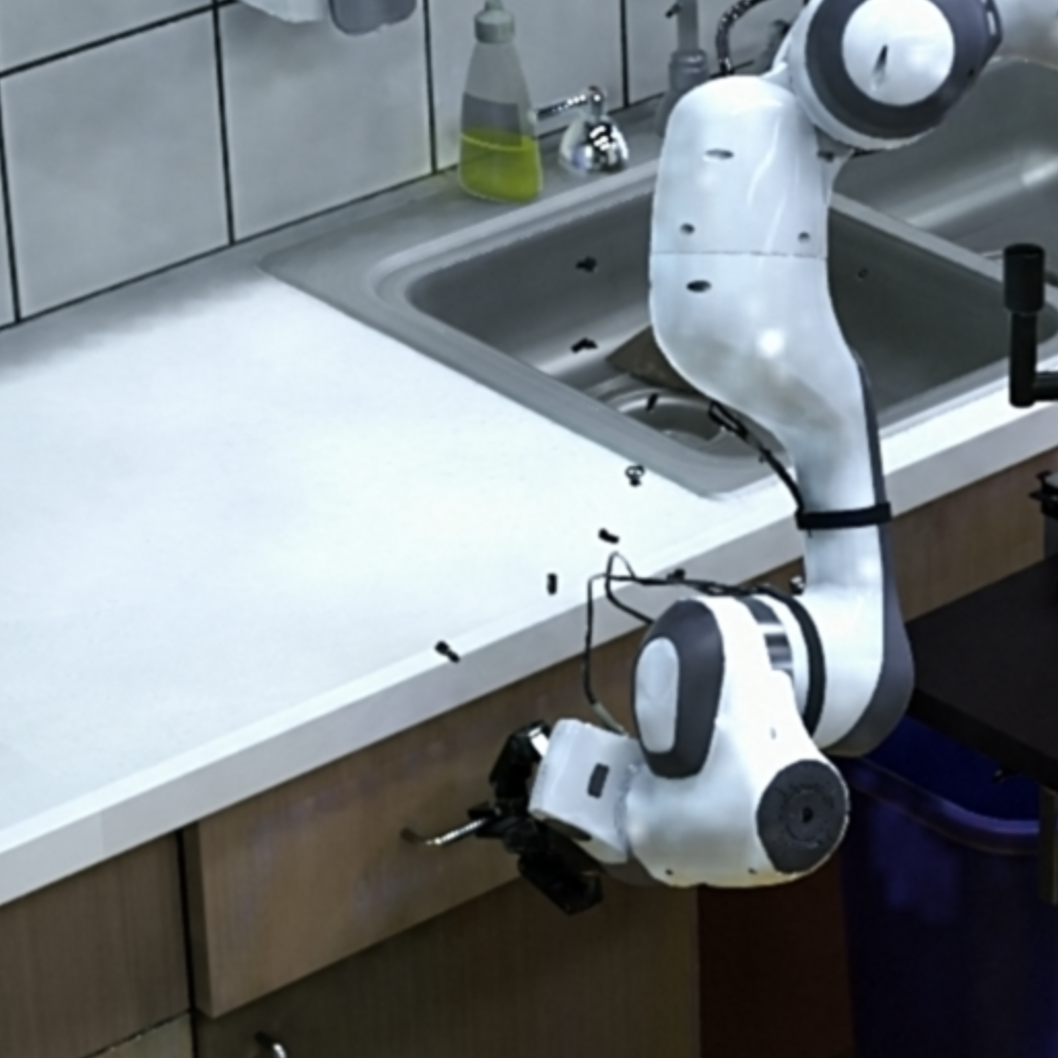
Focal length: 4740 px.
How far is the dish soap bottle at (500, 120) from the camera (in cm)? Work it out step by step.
Real size: about 12.9 cm
Edge pixels: (500, 43), (500, 201)
Size in pixels = 201 - 43 = 158 px
Depth = focal length * real size / size in pixels = 4740 * 12.9 / 158 = 387.0 cm
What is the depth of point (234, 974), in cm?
309.0
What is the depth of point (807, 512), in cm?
298.5
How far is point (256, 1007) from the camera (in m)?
3.143
